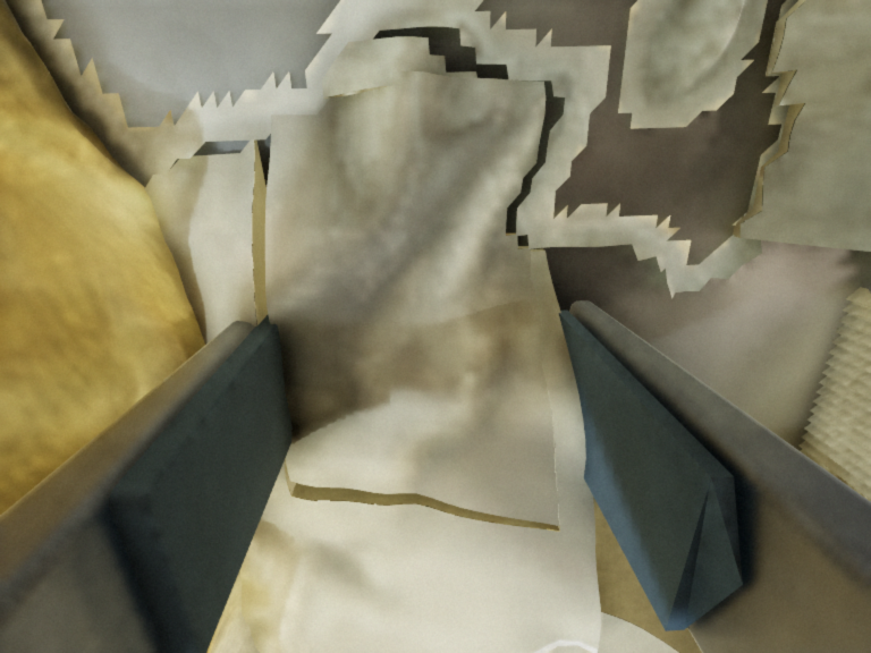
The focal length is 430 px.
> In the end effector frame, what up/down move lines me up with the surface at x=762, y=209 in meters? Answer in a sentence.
It's 0.026 m up.
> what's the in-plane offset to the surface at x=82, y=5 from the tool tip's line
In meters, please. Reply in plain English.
0.051 m to the left and 0.057 m up, then it's aligned.
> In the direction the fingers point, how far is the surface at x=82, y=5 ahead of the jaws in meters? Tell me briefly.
0.011 m forward.
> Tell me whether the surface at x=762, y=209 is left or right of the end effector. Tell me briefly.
Right, judging by the image.
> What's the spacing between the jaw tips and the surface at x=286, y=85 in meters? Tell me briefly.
Around 0.052 m to the surface at x=286, y=85.
